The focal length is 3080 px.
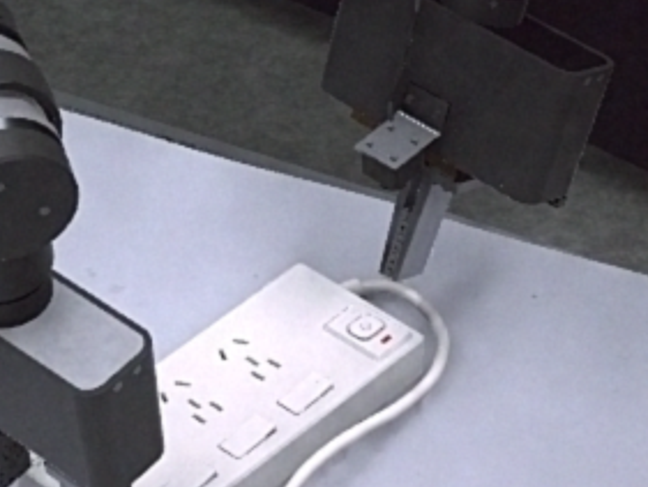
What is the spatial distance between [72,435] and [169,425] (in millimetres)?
200

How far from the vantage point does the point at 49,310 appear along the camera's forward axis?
4.403 feet

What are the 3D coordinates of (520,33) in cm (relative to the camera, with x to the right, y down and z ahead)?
(9.7, -10.4, 153.7)

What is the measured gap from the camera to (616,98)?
8.851 ft

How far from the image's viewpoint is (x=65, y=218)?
119.8 centimetres

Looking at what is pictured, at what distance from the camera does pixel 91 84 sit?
2.85 metres

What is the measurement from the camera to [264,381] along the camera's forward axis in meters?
1.56

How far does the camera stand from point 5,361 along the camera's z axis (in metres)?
1.34

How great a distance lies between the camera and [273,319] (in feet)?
5.25

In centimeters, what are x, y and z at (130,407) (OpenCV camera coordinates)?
(-8.4, 7.1, 133.2)

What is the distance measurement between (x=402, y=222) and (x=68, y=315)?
30.0 cm

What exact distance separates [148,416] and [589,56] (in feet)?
1.07

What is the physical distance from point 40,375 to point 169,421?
223mm

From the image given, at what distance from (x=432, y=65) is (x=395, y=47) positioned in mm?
24

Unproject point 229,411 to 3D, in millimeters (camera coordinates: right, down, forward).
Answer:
(-47, 84, 1545)

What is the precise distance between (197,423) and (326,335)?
0.10 m

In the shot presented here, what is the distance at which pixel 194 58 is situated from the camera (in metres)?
2.89

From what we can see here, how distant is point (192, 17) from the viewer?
294.2cm
